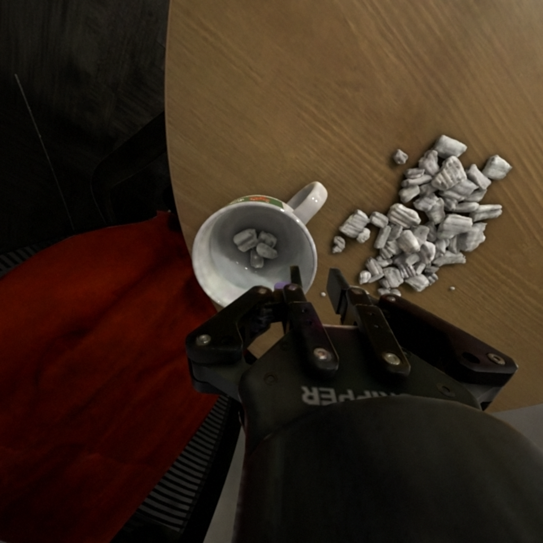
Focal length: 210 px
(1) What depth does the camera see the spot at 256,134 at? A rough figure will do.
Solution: 22 centimetres
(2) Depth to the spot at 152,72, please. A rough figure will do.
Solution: 75 centimetres
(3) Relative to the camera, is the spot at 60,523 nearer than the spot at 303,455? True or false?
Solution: false
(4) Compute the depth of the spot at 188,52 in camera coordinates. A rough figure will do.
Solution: 19 centimetres
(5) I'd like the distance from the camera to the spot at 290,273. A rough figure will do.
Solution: 15 centimetres
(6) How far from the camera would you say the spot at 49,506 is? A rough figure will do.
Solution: 22 centimetres
